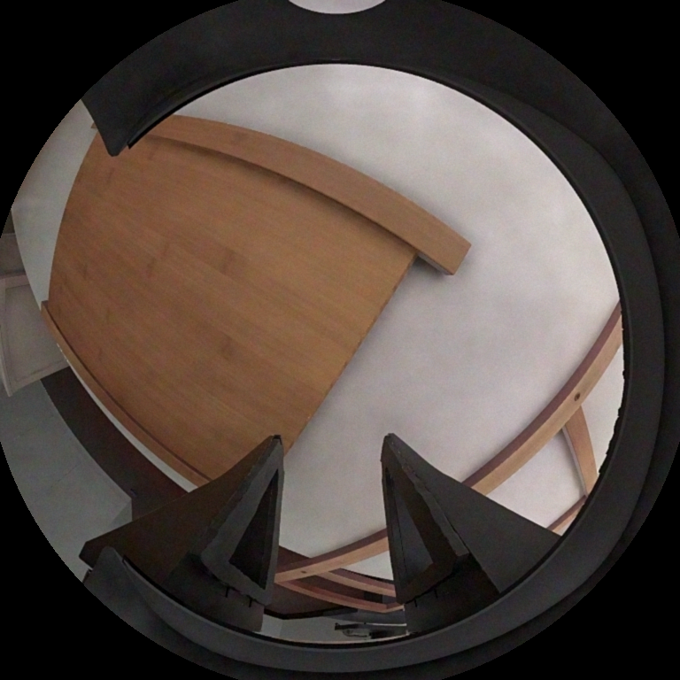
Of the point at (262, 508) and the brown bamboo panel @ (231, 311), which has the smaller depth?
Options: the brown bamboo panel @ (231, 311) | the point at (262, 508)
the point at (262, 508)
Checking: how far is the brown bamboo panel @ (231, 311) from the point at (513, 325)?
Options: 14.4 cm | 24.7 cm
14.4 cm
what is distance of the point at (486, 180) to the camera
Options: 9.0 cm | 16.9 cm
9.0 cm
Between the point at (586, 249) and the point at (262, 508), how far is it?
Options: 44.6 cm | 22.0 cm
22.0 cm
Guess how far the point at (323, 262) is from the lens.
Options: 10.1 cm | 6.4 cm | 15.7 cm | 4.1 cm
10.1 cm
